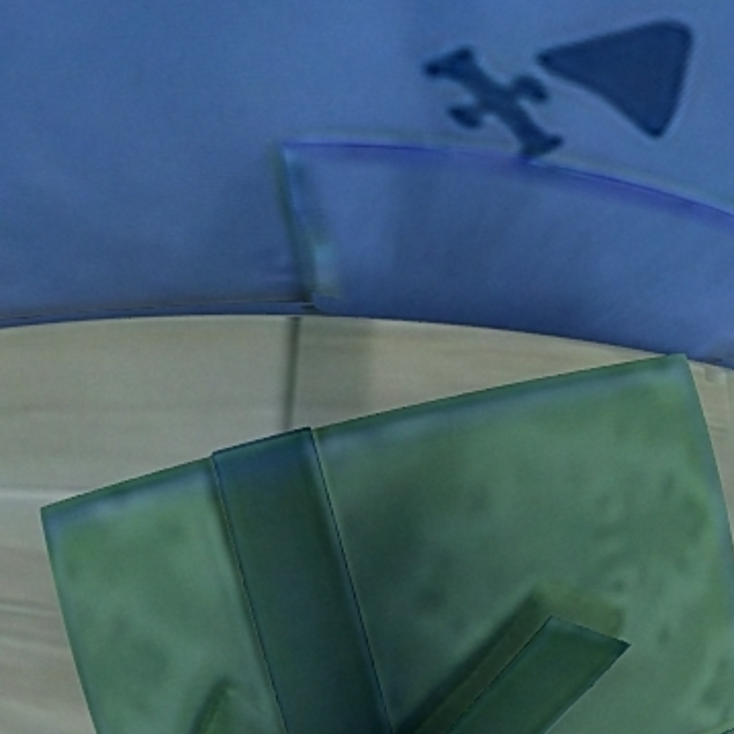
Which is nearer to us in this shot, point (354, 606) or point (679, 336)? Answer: Point (354, 606).
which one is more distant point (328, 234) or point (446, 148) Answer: Point (328, 234).
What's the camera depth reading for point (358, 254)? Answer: 19.4 centimeters.
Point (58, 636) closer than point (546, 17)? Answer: Nope.
